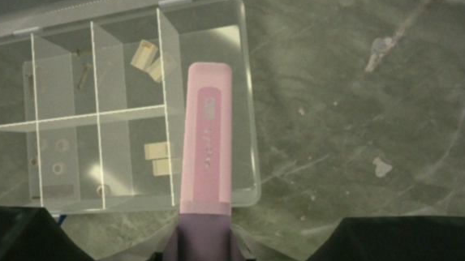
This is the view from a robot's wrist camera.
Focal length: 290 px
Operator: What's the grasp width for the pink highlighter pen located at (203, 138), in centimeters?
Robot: 2.3
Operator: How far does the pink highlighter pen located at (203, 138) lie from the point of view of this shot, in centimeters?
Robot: 13.8
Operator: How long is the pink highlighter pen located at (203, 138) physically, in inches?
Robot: 3.1
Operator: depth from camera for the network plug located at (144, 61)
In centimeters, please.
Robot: 21.8
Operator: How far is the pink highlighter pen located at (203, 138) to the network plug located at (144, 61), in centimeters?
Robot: 10.9
